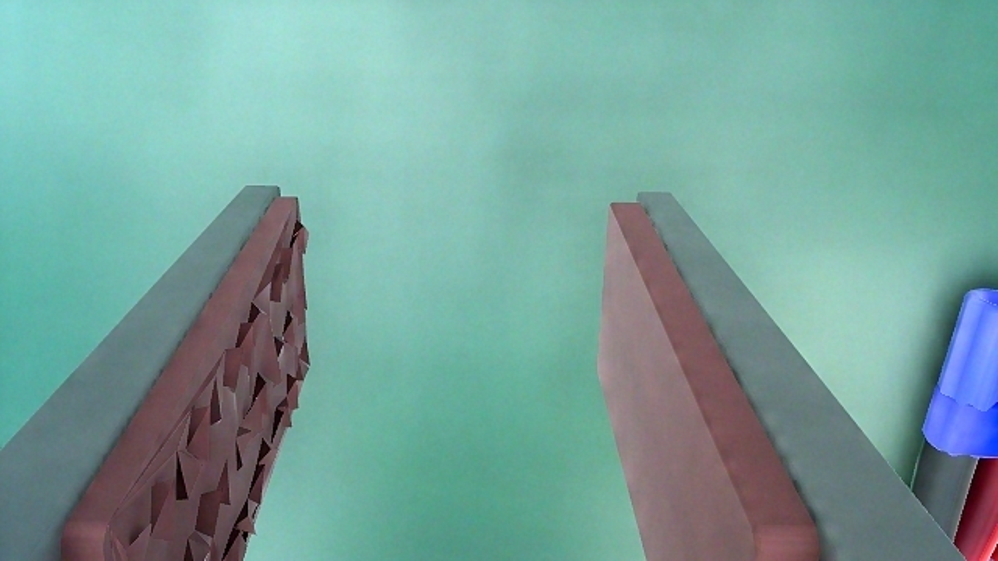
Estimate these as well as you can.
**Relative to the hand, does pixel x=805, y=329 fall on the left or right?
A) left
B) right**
B

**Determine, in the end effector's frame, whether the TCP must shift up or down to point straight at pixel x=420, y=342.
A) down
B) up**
A

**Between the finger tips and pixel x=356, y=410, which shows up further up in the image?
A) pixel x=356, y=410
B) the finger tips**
B

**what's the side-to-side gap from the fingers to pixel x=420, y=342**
Left by 7 millimeters.

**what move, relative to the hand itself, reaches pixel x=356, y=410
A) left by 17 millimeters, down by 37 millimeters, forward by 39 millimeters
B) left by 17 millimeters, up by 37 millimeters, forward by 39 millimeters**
A

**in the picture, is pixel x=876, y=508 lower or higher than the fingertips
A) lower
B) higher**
A

